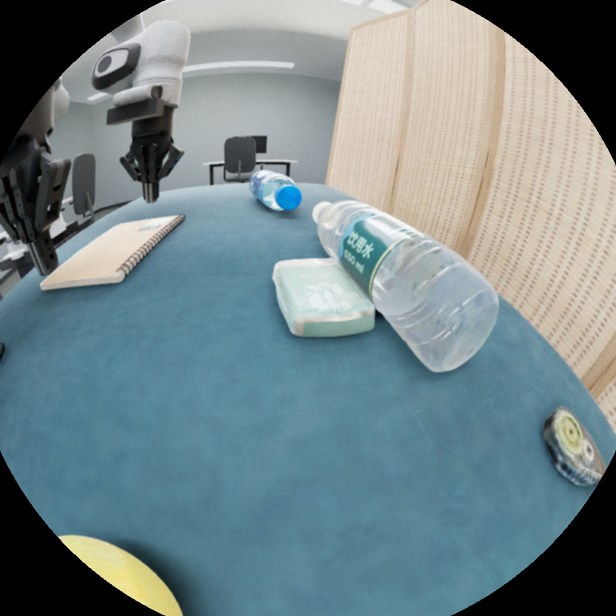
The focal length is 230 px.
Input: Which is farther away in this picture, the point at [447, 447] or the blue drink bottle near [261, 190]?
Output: For the point at [447, 447] versus the blue drink bottle near [261, 190], the deeper object is the blue drink bottle near [261, 190].
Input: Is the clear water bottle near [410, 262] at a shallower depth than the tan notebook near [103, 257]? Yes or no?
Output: yes
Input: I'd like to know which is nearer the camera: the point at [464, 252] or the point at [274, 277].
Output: In the comparison between the point at [464, 252] and the point at [274, 277], the closer to the camera is the point at [274, 277].
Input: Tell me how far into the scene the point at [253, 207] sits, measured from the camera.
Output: The z-distance from the camera to the point at [253, 207] is 418 millimeters.
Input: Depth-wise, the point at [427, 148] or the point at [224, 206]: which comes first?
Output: Comparing the point at [427, 148] with the point at [224, 206], the nearer to the camera is the point at [224, 206].
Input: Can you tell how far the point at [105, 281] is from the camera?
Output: The point at [105, 281] appears at a camera distance of 172 millimeters.
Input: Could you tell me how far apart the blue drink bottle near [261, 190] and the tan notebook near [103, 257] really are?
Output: Straight-line distance, the blue drink bottle near [261, 190] to the tan notebook near [103, 257]: 277 millimeters.
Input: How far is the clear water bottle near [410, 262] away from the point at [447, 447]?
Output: A straight line from the clear water bottle near [410, 262] to the point at [447, 447] would be 100 millimeters long.
